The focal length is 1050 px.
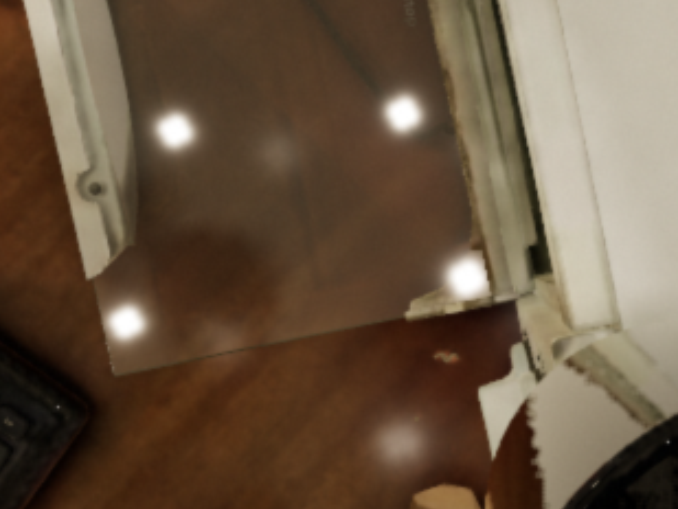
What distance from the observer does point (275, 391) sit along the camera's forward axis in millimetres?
477

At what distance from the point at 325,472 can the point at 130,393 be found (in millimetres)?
94

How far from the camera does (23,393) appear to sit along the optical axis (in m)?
0.472

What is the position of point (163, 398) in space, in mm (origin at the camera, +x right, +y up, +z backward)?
(-77, -64, -484)

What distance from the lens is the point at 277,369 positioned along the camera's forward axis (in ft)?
1.565

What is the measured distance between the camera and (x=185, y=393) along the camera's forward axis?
0.482 meters

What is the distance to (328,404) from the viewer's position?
0.474 metres

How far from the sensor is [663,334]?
7.24 inches

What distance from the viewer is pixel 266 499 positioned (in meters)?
0.478

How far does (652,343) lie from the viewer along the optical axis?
0.579 ft

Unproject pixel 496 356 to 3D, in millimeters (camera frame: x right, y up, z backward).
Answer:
(71, -46, -464)

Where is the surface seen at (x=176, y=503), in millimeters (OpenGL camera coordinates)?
(-72, -112, -484)

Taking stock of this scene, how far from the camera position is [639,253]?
258mm
